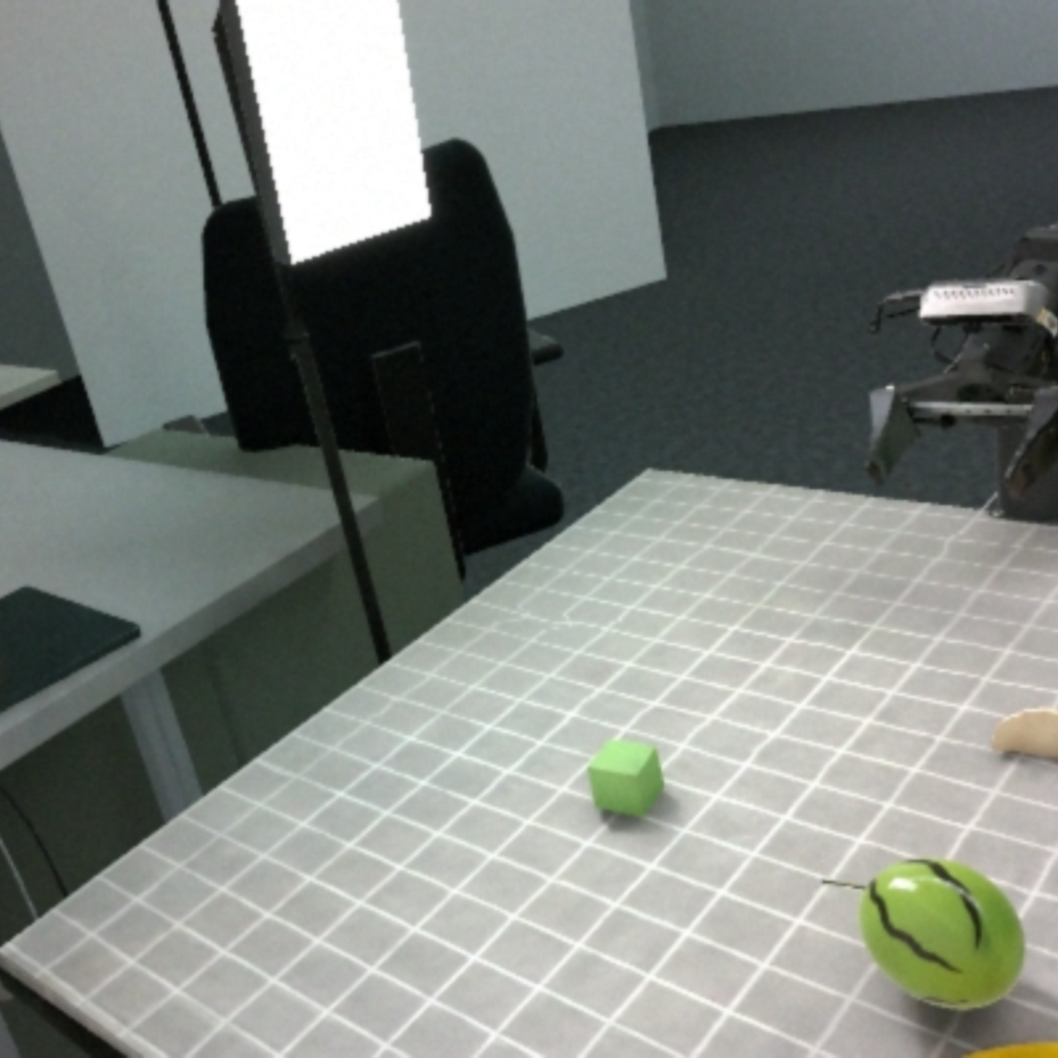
How wide does the green watermelon measure? Spell it out.
=> sixty-eight millimetres
How wide does the green cube block measure? Spell it out.
=> fifty-three millimetres
In this picture, how far from the camera is the green cube block? Spell it out.
=> eight hundred fourteen millimetres
